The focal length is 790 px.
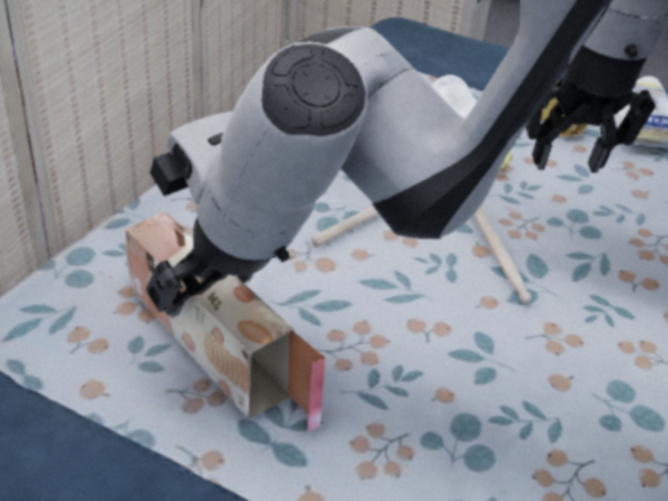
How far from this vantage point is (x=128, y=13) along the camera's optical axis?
1168mm

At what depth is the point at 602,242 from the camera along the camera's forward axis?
104.4 cm

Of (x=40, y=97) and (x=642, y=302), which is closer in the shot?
(x=642, y=302)

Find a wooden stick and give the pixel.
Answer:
(511, 274)

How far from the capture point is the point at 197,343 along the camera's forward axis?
31.14 inches

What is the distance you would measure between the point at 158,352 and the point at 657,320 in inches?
22.41

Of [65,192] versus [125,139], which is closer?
[65,192]

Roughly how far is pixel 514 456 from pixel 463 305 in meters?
0.220

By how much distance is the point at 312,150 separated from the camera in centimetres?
51.7

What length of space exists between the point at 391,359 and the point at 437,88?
1.902 feet

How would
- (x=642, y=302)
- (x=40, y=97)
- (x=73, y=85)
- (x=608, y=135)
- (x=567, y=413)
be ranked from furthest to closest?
1. (x=73, y=85)
2. (x=40, y=97)
3. (x=642, y=302)
4. (x=608, y=135)
5. (x=567, y=413)

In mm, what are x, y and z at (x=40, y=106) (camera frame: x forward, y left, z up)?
(1016, 376, 185)

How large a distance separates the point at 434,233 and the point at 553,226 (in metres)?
0.513

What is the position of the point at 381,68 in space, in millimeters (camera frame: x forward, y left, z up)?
(580, -35, 133)

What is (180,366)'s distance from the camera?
0.811 meters

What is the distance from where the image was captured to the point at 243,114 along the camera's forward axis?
0.529 metres

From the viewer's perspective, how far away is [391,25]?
1603 millimetres

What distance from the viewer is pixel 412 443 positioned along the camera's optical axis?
75.2cm
